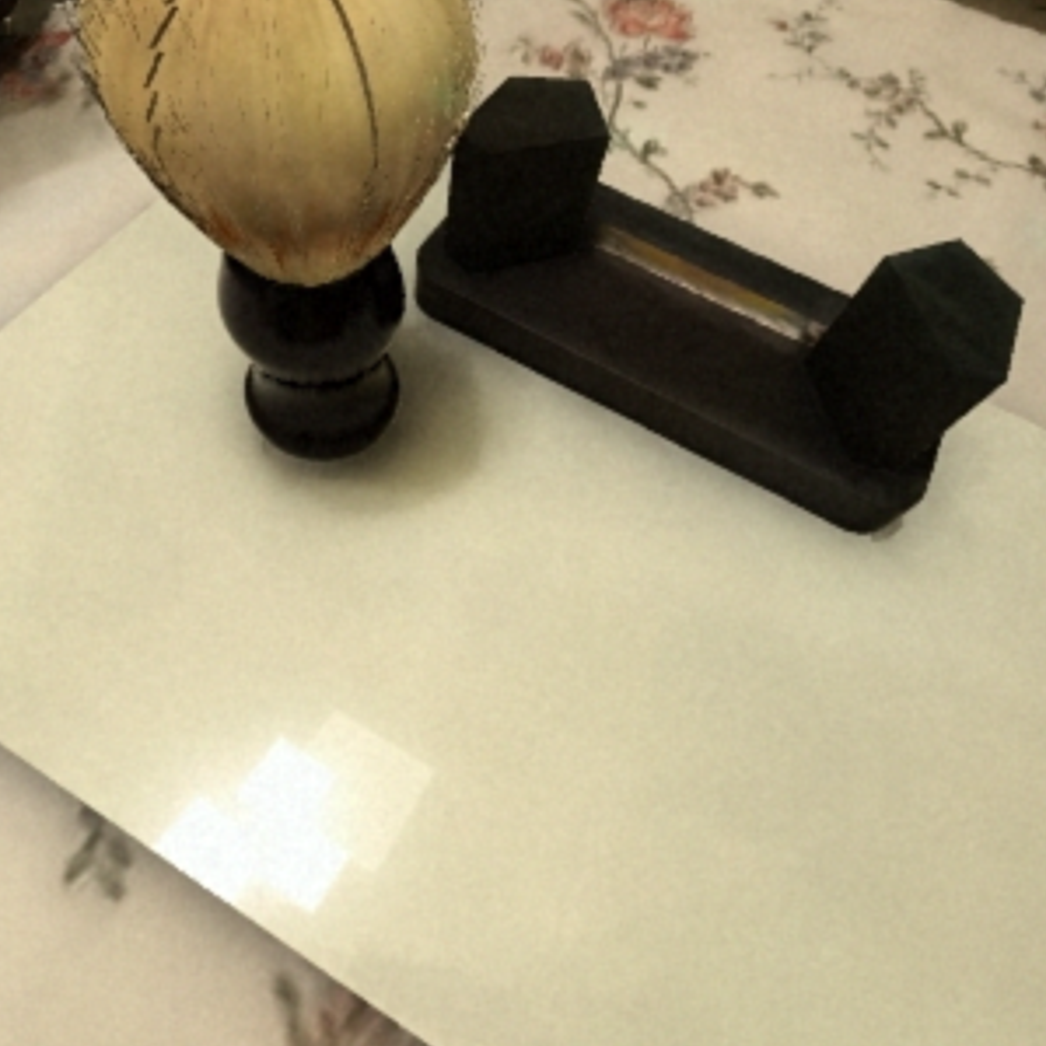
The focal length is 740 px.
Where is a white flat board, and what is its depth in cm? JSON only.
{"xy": [666, 655], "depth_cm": 16.1}
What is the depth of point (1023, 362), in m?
0.220
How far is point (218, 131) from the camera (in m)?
0.090
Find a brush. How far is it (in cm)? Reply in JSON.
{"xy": [316, 5], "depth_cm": 8.6}
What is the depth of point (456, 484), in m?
0.176
